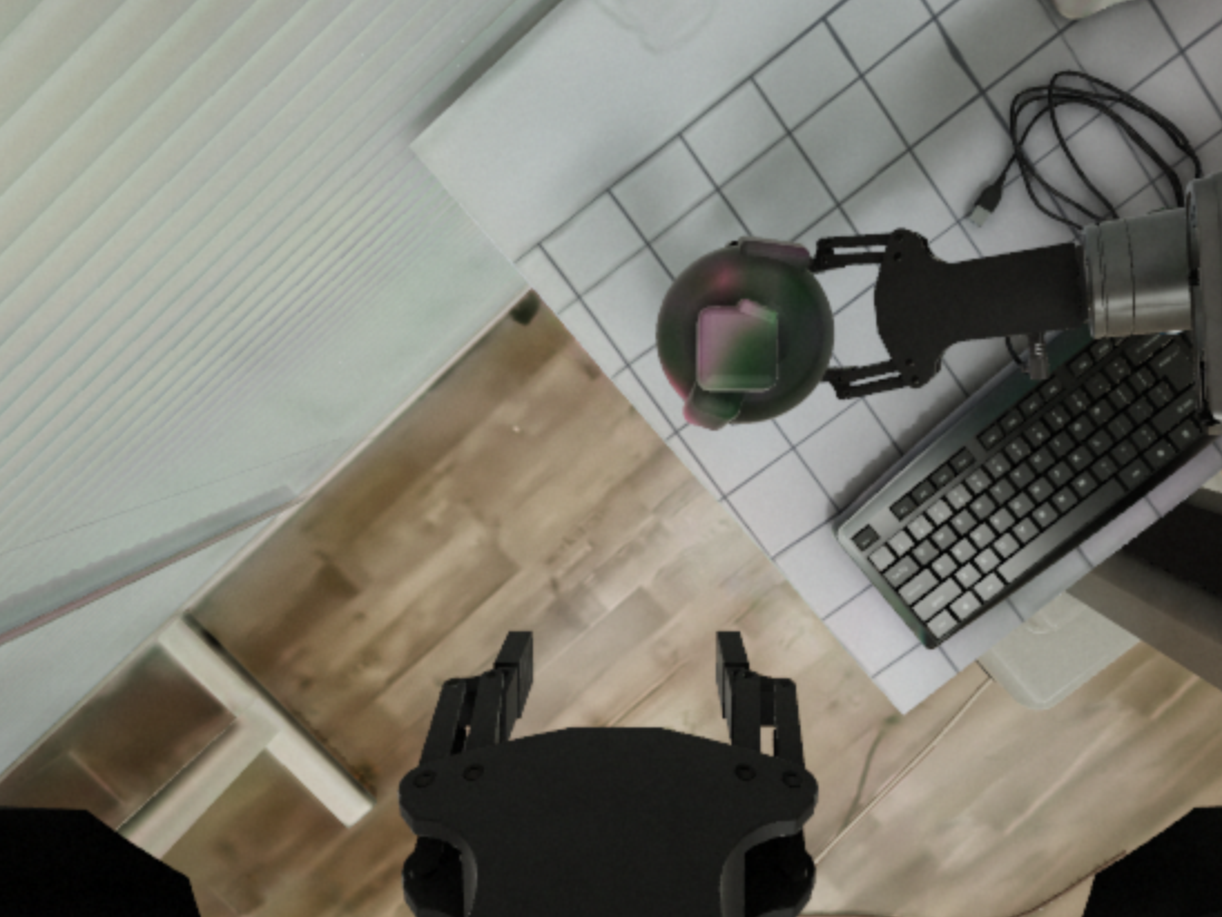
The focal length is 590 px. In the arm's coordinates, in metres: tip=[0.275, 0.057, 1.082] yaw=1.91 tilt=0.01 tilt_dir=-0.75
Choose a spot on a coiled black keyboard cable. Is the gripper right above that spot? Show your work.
Coiled black keyboard cable: pixel (980, 213)
Where the gripper would land: (652, 383)
Gap right in the image ≈ 0.260 m
Gap up in the image ≈ 0.202 m
Image right, in the arm's axes = (cos(yaw), sin(yaw)) = (cos(1.91), sin(1.91)) = (-0.333, 0.943)
Image up, in the arm's axes = (-sin(yaw), cos(yaw)) = (-0.943, -0.333)
Move = gap right × image right + gap up × image up = 0.260 × (-0.333, 0.943) + 0.202 × (-0.943, -0.333) = (-0.277, 0.178) m
Target = tip + move = (0.275, 0.057) + (-0.277, 0.178) = (-0.002, 0.235) m
Distance to move = √((-0.277)² + 0.178²) = 0.329 m
Lined up (within 0.02 m)? 0.329 ≥ 0.02, so no
